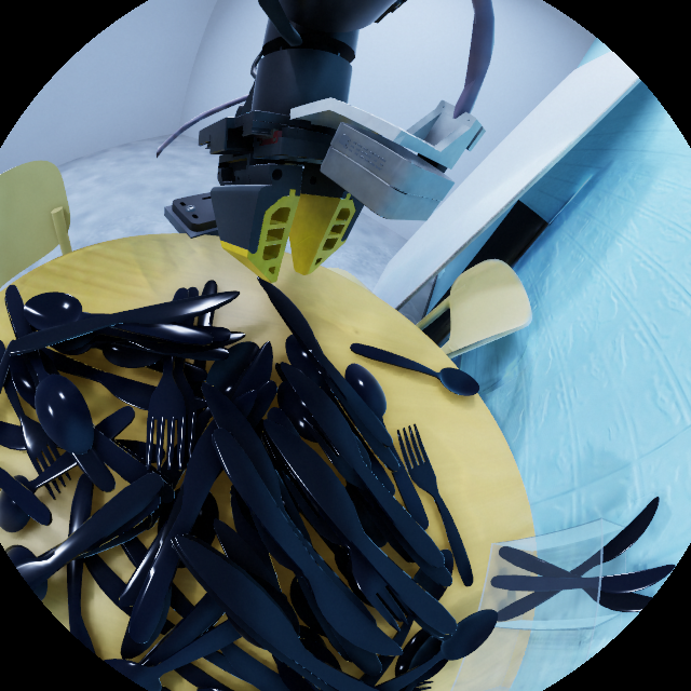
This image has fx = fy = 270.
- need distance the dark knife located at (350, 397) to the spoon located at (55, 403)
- approx. 0.182 m
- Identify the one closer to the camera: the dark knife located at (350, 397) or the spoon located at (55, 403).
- the spoon
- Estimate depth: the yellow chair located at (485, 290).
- approx. 0.557 m
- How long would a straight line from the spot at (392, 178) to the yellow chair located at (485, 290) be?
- approx. 0.570 m
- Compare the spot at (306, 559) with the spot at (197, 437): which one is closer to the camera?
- the spot at (306, 559)
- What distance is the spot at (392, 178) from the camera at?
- approx. 0.077 m
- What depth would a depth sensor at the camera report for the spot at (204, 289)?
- approx. 0.201 m
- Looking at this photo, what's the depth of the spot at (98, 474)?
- approx. 0.084 m
